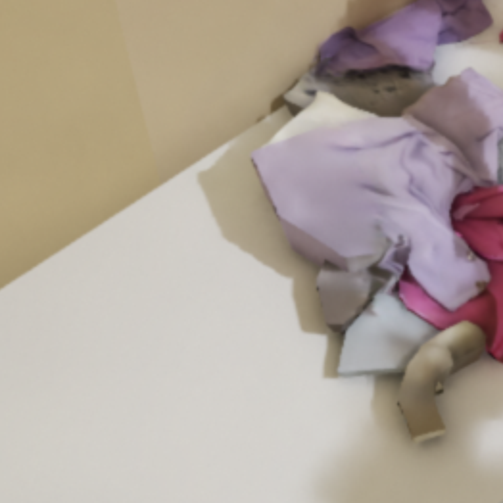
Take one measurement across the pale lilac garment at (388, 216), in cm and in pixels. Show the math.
Actual span ≈ 19.3 cm
Edges: (296, 253), (496, 175)
Apparent span = √((496 - 296)² + (253 - 175)²) = 215 px
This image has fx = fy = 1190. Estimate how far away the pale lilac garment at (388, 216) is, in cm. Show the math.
Distance = focal length × actual span / apparent span = 1190 × 19.3 / 215 = 106.8 cm
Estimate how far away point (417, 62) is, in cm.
116.1
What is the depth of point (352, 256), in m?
1.02
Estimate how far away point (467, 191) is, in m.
1.07
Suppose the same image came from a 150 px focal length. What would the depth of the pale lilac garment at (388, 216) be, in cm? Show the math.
Distance = focal length × actual span / apparent span = 150 × 19.3 / 215 = 13.5 cm
